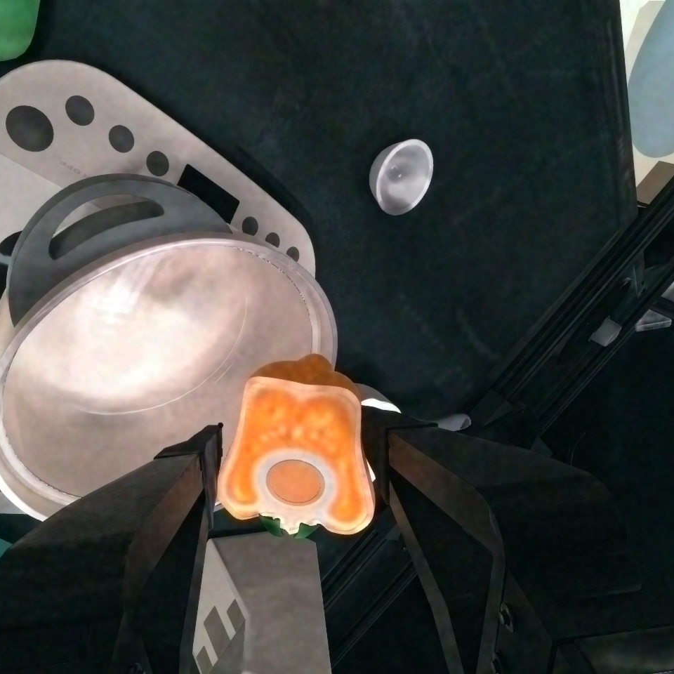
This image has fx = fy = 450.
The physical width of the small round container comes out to 3.9 centimetres.
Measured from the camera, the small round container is 25.5 centimetres away.
